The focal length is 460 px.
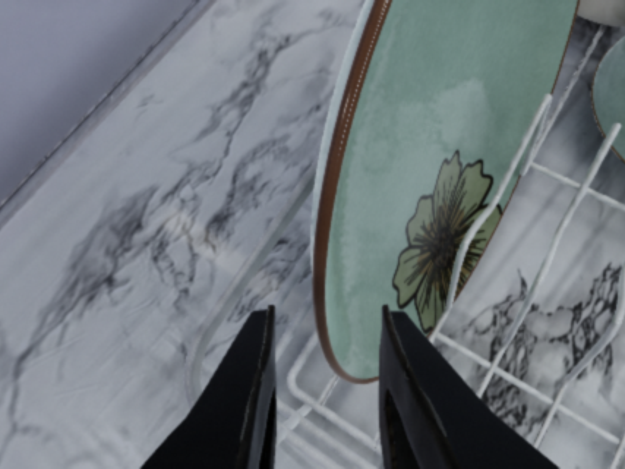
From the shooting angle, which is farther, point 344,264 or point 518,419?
point 518,419

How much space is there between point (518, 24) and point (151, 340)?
24.5 centimetres

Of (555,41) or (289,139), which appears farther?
(289,139)

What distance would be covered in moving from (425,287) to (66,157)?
0.256 meters

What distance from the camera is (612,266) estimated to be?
0.261 metres

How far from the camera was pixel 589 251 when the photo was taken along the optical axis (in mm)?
265

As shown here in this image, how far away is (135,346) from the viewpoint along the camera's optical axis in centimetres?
26.2

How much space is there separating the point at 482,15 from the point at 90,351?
0.258 meters

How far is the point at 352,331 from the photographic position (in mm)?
167

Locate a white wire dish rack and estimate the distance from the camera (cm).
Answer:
(624, 287), 17.4 cm

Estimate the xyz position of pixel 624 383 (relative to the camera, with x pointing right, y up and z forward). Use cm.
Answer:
(15.9, -7.6, 24.0)

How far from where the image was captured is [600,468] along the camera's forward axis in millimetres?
228

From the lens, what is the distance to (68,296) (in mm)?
275

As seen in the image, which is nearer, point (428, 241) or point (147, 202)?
point (428, 241)

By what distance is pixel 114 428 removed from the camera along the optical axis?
0.813 feet

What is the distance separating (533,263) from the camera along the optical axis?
0.867ft

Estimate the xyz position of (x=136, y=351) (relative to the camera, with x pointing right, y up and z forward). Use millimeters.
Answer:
(-100, -66, 261)

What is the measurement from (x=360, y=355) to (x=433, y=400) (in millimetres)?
109
